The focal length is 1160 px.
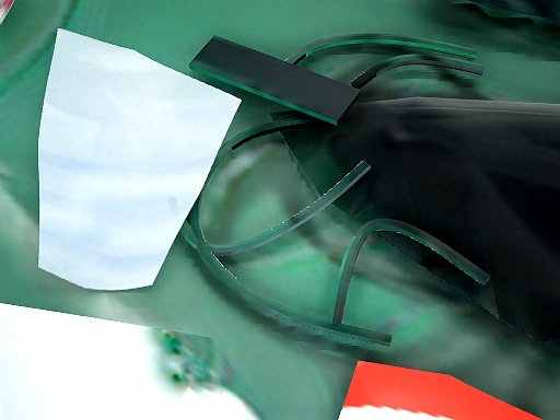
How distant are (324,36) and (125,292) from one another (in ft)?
0.549

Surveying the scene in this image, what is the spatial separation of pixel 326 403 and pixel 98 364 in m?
0.093

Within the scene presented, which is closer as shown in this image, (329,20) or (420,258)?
(420,258)

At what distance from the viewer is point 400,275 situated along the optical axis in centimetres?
50.2

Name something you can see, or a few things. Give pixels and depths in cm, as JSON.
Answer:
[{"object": "white tapered sheet", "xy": [129, 179], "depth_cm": 50.2}, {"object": "black bag", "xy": [476, 187], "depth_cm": 48.6}]

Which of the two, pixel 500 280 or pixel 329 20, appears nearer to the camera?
pixel 500 280

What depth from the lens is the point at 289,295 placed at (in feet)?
1.614

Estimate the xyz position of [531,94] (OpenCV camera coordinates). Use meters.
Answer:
(0.121, -0.056, 0.558)

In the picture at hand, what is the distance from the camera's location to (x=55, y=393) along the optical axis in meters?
0.450

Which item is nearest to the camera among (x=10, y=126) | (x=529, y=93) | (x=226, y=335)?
(x=226, y=335)

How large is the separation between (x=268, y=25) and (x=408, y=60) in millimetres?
71

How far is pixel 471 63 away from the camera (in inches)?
21.71

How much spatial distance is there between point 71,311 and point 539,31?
272 mm

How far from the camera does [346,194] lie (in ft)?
1.667

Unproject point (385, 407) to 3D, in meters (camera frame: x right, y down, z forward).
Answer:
(0.041, 0.077, 0.449)

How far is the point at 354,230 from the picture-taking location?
0.511 metres

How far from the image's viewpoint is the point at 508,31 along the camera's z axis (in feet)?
1.894

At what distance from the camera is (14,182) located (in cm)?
50.8
